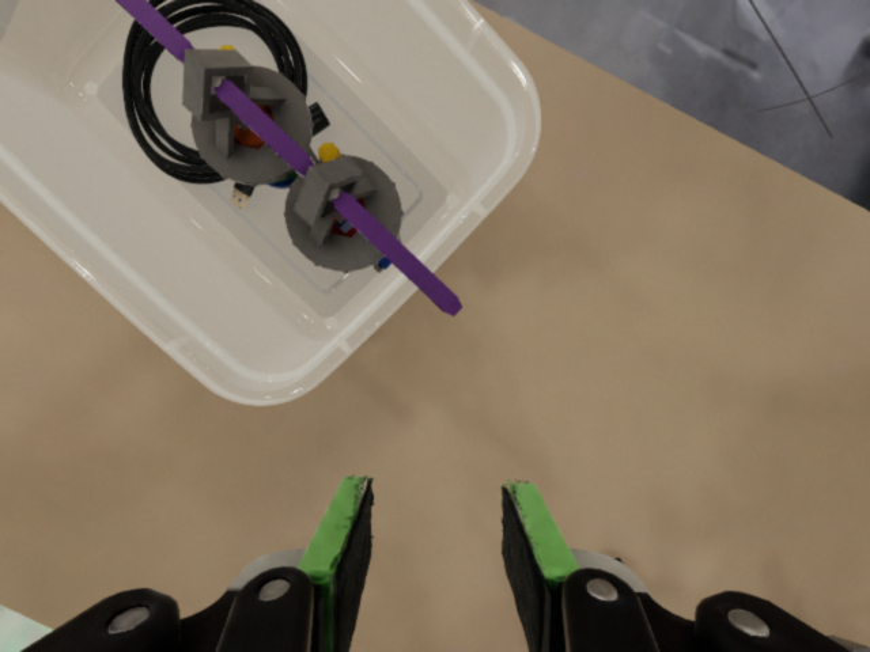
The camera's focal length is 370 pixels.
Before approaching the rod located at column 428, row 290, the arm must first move 3 mm to the left and 67 mm up.
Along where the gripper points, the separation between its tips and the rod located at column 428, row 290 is 62 mm.
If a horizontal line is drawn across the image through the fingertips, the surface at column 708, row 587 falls below it.
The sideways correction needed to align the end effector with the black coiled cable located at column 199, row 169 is 170 mm to the left.
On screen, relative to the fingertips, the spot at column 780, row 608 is lower.
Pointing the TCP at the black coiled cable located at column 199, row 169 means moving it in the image up.
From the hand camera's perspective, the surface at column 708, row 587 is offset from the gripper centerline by 168 mm down.
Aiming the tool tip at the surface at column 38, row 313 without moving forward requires 311 mm to the left and 55 mm up.
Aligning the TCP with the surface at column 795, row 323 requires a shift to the right.
